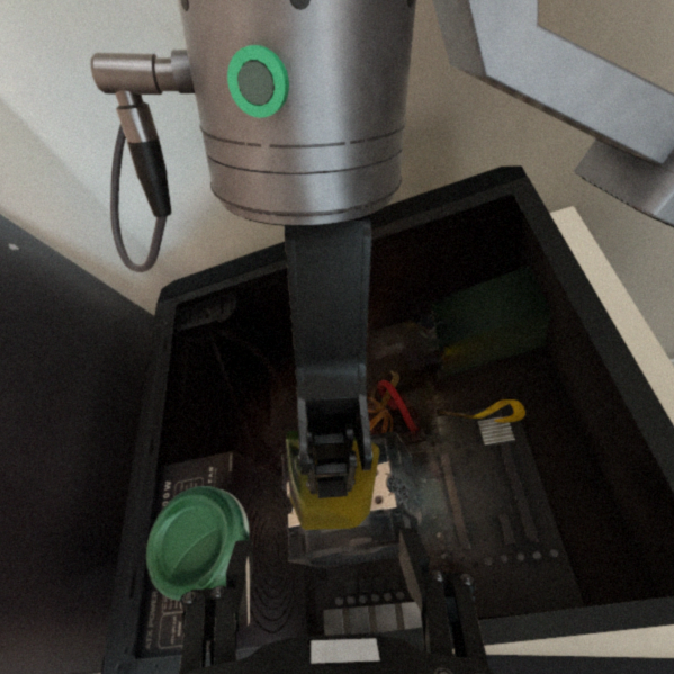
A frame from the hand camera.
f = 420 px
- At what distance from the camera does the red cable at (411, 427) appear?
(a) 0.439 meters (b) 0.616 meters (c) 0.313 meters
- (a)
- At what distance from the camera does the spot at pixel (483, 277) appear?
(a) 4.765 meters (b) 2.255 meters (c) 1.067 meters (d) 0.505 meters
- (d)
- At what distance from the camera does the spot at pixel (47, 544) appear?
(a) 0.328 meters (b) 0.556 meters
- (a)
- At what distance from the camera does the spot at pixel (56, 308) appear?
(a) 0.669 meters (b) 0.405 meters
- (b)
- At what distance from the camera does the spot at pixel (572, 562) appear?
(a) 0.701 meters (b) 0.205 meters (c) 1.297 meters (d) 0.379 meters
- (d)
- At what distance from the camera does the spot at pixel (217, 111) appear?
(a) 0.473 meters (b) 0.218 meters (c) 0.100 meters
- (c)
